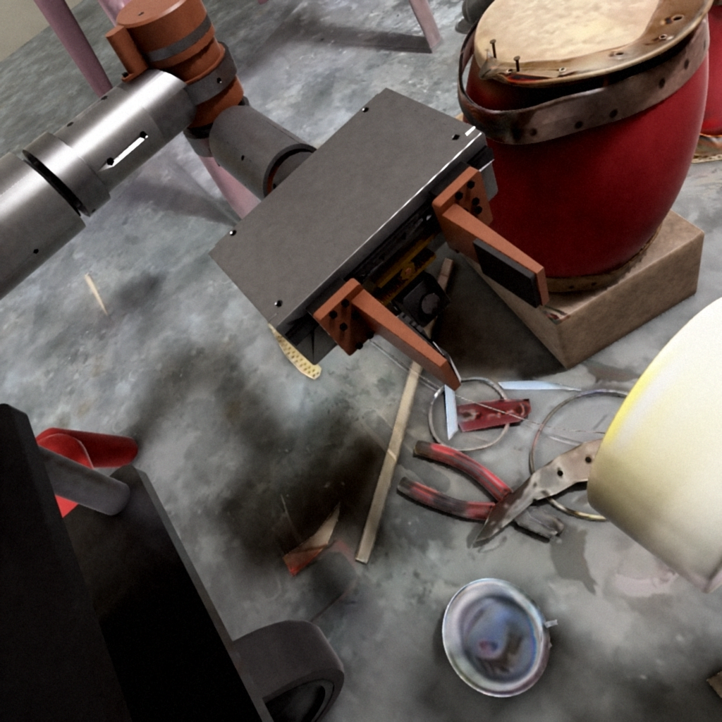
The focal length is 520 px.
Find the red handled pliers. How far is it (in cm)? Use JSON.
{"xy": [460, 460], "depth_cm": 54.1}
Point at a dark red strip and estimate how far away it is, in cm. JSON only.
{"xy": [486, 418], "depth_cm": 56.5}
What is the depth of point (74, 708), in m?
0.165
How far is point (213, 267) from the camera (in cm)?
88.1
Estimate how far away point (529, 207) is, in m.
0.404
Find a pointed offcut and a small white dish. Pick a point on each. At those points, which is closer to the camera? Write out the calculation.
Pointed offcut: pixel (317, 540), depth ~ 56.4 cm
Small white dish: pixel (507, 662), depth ~ 44.6 cm
Comparison: 44.6 < 56.4
Answer: small white dish
